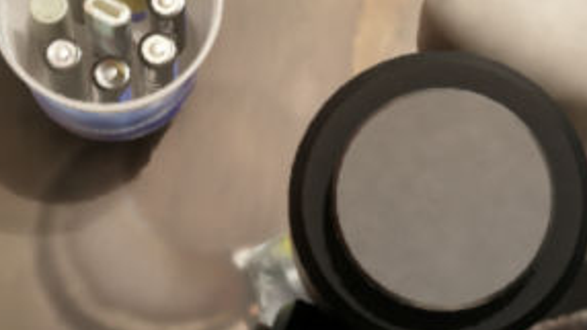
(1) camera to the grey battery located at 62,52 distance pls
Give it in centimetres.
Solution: Depth: 80.2 cm.
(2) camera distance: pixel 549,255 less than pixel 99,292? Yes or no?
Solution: Yes
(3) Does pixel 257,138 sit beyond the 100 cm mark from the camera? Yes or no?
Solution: No
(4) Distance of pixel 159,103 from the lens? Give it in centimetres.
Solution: Roughly 80.4 cm.
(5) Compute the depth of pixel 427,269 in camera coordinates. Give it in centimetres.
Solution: Estimated at 46.3 cm.
